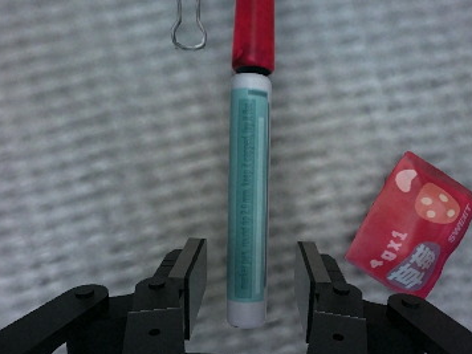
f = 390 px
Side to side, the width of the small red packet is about 4.1 centimeters.
